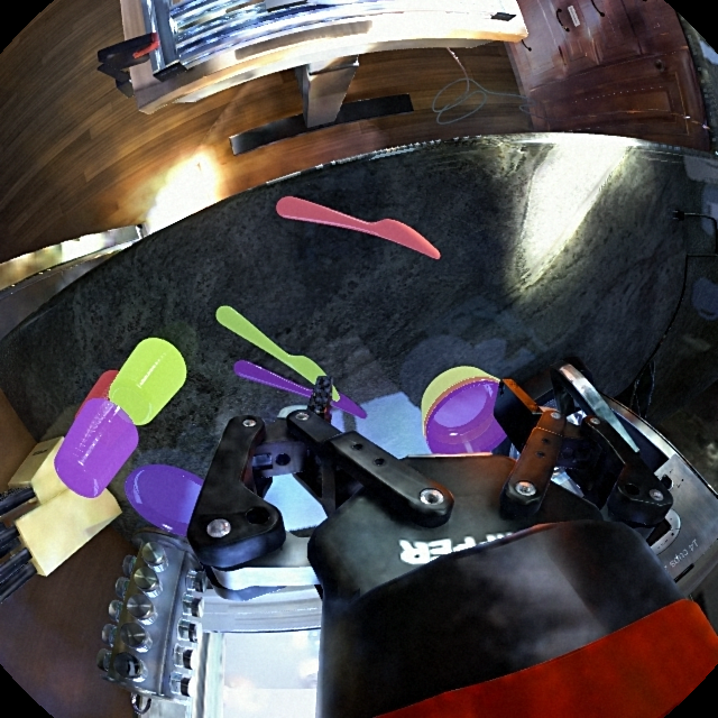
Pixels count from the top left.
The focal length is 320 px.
> Distance of the spot at pixel column 490, row 524 from the lens?
7 cm.
> Distance of the green plastic knife seen at column 301, row 365 from the lens?
36 cm.
> Distance of the green cup seen at column 165, row 365 from the lens?
31 cm.
> Distance of the spot at pixel column 245, row 587 from the lens?
6 cm.
